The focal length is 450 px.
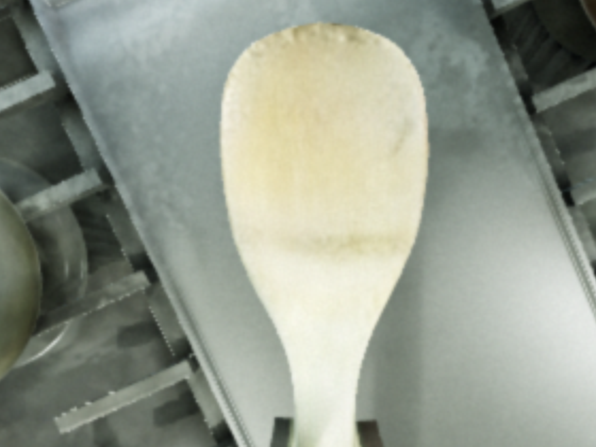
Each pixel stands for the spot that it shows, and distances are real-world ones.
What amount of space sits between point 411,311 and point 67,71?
0.791ft

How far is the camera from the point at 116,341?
1.033ft

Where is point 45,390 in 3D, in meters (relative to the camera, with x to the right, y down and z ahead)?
(-0.176, 0.118, 0.317)

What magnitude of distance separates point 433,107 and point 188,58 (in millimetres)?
143

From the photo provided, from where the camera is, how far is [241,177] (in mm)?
136

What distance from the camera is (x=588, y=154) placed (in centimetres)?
30.2

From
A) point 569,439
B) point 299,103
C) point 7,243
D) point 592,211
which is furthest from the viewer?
point 592,211

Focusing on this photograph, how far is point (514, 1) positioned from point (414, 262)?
0.157 metres

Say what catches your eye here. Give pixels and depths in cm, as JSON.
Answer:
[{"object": "wooden spoon", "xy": [320, 239], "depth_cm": 14.1}]

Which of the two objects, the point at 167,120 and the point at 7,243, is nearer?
the point at 7,243

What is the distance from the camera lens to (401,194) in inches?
5.37

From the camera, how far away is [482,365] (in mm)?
258

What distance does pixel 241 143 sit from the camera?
135 millimetres

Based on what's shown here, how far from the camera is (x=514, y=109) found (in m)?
0.258

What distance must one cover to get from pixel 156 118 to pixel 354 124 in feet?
0.549

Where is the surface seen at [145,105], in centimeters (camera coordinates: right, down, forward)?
(-8.7, -6.7, 26.8)

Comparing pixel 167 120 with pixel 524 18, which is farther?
pixel 524 18

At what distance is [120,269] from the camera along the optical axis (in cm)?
31.5
